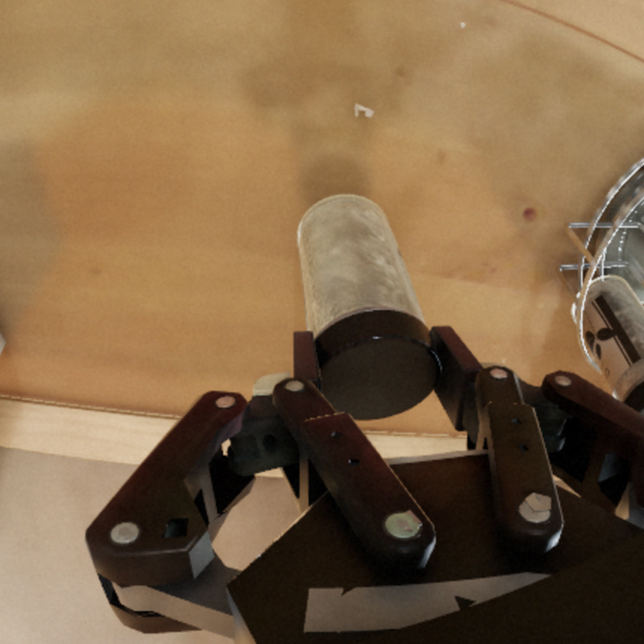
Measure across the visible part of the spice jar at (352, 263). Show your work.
Actual span ≈ 4.0 cm
Edges: (301, 270), (402, 257)
Span in the image = √((402 − 301)² + (270 − 257)²) = 102 px
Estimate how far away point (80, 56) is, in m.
0.178
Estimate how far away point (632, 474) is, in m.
0.093
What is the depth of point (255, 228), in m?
0.249
